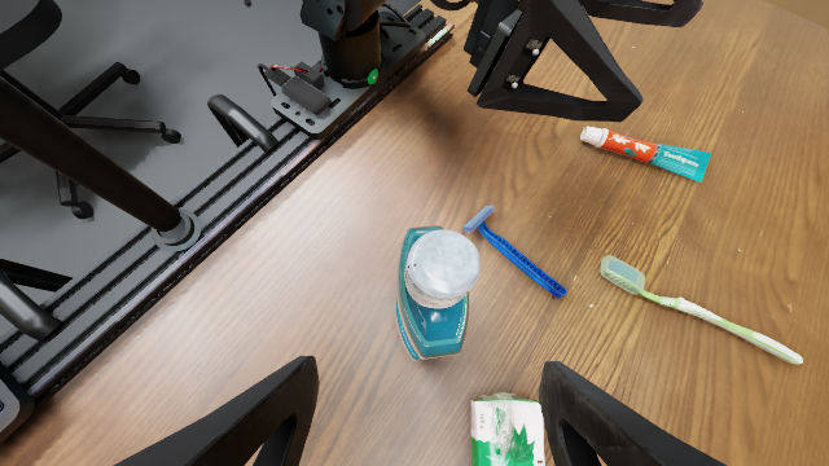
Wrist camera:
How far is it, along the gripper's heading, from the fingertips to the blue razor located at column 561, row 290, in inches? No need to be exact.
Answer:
8 in forward.
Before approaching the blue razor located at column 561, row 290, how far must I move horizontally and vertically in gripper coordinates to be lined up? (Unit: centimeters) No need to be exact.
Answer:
It's 13 cm right and 8 cm down.
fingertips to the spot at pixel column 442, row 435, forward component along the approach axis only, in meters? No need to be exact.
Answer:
0.12 m.
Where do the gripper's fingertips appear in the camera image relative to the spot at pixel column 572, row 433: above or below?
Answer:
The gripper's fingertips appear above the spot at pixel column 572, row 433 in the camera image.
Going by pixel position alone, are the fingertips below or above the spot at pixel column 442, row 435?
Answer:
The fingertips appear above the spot at pixel column 442, row 435 in the image.
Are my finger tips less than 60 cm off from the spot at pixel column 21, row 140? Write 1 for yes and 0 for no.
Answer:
1
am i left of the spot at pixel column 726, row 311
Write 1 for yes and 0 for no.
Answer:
1
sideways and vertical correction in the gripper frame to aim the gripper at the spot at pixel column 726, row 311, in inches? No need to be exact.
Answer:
It's 12 in right and 4 in down in the gripper's frame.
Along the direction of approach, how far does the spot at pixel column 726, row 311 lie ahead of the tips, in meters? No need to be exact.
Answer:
0.20 m ahead.
